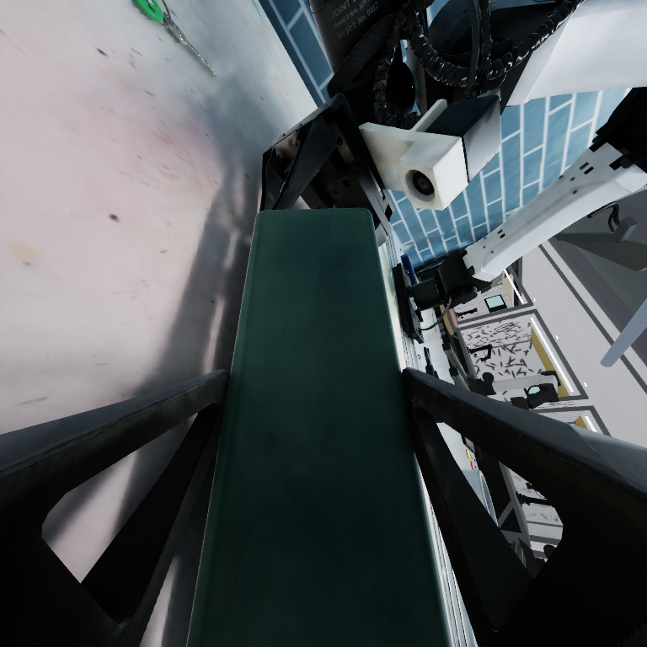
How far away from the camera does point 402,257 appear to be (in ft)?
2.16

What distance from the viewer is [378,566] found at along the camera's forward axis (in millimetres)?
64

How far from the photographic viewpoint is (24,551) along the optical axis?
2.9cm

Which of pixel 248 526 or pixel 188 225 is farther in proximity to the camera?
pixel 188 225

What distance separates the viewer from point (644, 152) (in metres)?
0.23

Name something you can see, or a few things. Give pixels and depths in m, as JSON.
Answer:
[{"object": "dark green case", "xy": [330, 425], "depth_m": 0.081}, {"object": "key", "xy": [152, 12], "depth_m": 0.139}]

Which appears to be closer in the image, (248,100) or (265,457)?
(265,457)

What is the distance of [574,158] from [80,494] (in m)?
0.93

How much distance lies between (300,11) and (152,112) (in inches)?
18.86

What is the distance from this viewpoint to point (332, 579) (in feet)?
0.21

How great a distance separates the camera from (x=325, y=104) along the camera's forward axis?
0.497 ft

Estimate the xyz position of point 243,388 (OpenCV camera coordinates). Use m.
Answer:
(-0.031, 0.026, 0.087)

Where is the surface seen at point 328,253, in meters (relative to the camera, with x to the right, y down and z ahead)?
(0.002, -0.037, 0.118)

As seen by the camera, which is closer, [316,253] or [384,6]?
[316,253]

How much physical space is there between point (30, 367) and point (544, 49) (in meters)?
0.34

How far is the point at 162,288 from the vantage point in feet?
0.33

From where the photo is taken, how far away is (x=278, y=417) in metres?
0.08

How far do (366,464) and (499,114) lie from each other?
178mm
